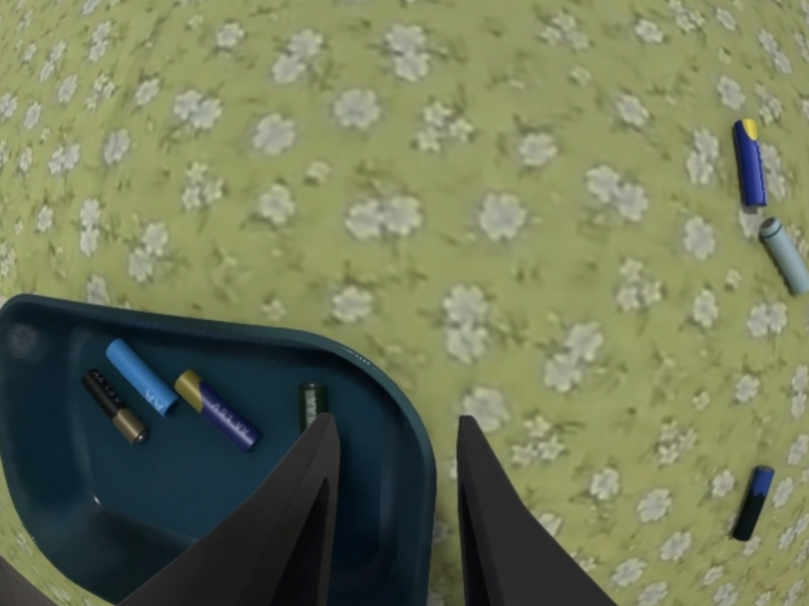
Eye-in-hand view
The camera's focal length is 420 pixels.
whats the distance gripper tips -> the surface at (419, 474)
A: 30mm
B: 55mm
=> B: 55mm
Left or right of the gripper: the surface at (502, 149)?
A: right
B: left
=> A: right
How far forward, along the gripper's axis, is the sky blue battery located at (127, 358) from the tips of the jaws?
A: 140mm
B: 66mm
C: 31mm
=> B: 66mm
